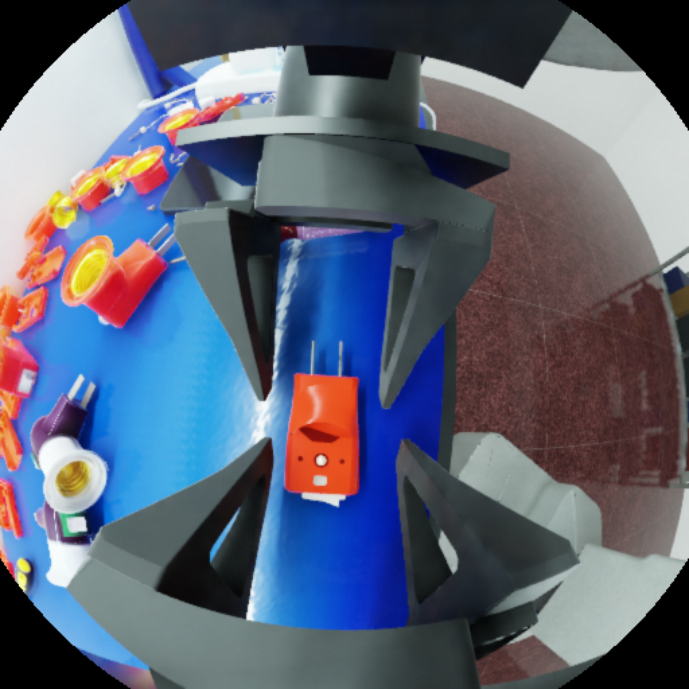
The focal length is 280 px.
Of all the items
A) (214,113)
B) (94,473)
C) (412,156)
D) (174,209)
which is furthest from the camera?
(214,113)

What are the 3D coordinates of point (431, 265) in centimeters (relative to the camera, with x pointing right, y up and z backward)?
(2.5, 2.3, -7.5)

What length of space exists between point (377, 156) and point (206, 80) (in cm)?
34.6

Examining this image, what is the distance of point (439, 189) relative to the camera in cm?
6.9

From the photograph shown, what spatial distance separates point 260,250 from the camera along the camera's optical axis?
0.097 m

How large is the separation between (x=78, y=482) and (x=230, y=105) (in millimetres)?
344

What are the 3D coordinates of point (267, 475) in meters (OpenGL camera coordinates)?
(-0.029, -0.050, -0.095)

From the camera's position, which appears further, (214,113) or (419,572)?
(214,113)

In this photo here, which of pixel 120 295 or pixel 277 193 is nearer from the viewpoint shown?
pixel 277 193

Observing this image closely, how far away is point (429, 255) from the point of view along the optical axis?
0.074 m

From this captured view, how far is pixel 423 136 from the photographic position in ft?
0.198

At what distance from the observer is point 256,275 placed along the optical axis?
0.387ft

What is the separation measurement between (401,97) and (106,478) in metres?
0.231

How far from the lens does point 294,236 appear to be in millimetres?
150

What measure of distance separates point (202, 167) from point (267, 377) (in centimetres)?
17.8

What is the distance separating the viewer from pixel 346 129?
60 millimetres

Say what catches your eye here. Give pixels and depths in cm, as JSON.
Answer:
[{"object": "red plug cover", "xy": [326, 416], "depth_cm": 10.8}, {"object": "red lamp socket", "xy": [148, 160], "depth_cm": 16.2}, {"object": "white lamp socket adapter", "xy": [58, 433], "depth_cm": 9.3}]

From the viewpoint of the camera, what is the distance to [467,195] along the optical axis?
0.068 m
